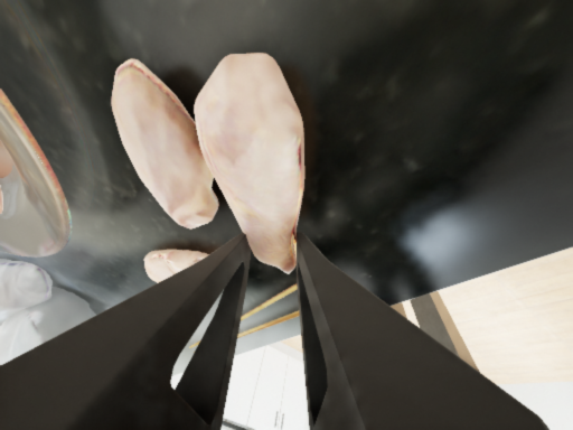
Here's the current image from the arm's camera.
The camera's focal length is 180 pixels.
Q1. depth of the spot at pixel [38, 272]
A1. Around 226 mm.

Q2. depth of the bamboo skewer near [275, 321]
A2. Around 187 mm.

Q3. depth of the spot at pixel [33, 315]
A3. Around 209 mm.

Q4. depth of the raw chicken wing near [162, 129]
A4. Around 71 mm.

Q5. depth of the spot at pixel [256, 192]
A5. Around 63 mm.

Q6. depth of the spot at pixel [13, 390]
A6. Around 21 mm.

